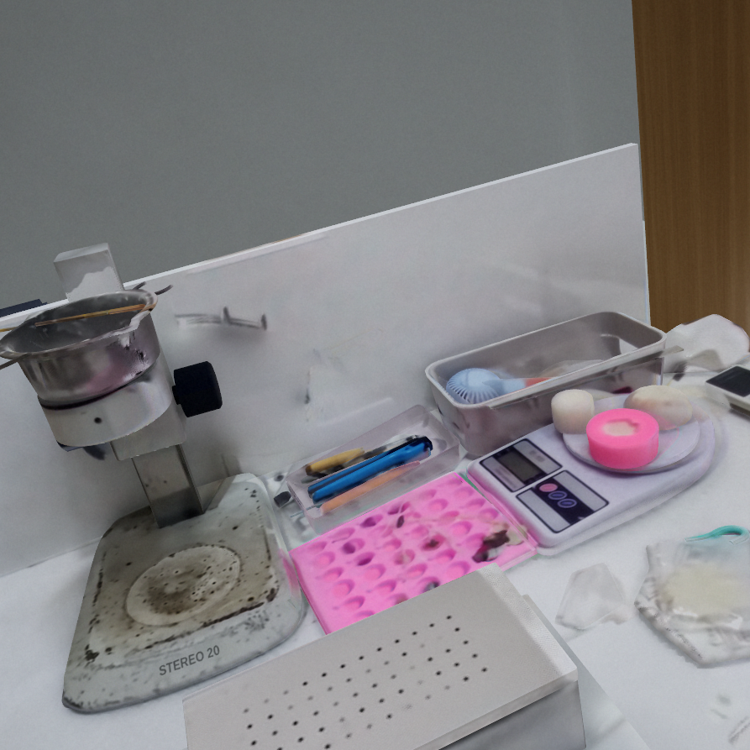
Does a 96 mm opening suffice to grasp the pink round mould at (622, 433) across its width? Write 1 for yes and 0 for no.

1

